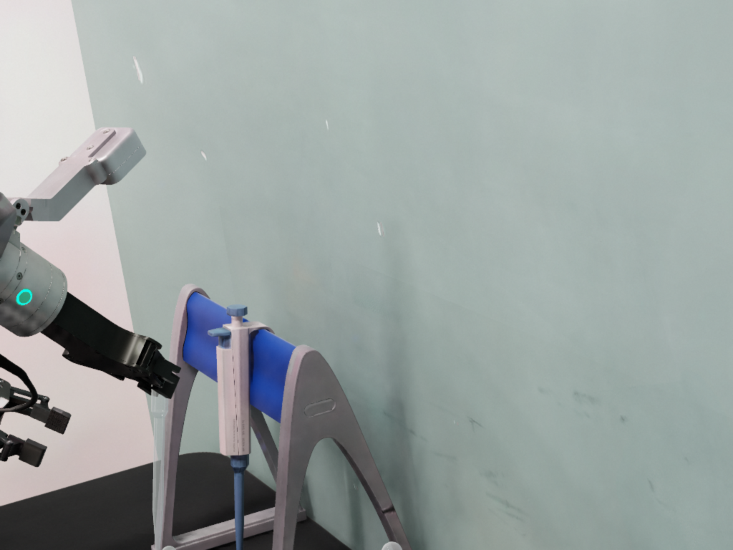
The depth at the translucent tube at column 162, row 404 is 1.30 m.
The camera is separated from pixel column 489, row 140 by 1.22 m.
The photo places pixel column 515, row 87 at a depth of 1.17 m.
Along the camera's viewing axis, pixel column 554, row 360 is 1.21 m out.
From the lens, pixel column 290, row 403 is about 1.42 m away.
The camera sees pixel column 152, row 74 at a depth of 1.91 m.
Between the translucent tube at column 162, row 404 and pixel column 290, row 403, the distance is 0.15 m.
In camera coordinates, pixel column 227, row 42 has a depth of 1.66 m.
